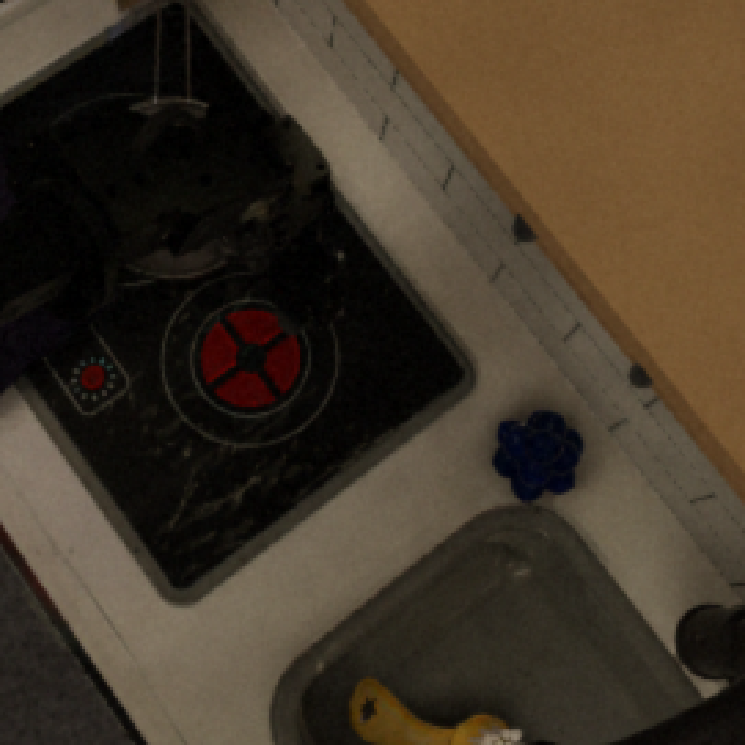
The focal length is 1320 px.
Operator: Is the blue grapes at pixel 542,452's width under 10 cm?
a) No b) Yes
Robot: b)
Operator: What's the depth to the blue grapes at pixel 542,452?
a) 99.0 cm b) 43.1 cm c) 65.3 cm
Robot: c)
